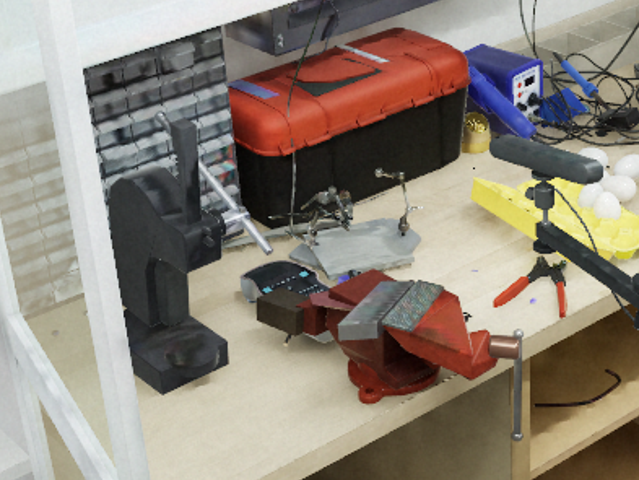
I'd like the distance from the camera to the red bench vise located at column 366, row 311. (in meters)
Around 1.96m.
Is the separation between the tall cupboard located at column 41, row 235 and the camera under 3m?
Yes.
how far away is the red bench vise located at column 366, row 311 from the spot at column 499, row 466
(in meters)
Around 0.51m.
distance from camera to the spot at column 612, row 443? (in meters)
Around 2.91m.
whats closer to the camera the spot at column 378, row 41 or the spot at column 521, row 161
The spot at column 521, row 161.
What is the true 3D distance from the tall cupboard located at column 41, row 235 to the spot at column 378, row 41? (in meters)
Around 1.27m.
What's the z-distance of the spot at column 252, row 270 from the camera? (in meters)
Around 2.31m.
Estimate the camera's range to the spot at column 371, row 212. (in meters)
Around 2.56m.
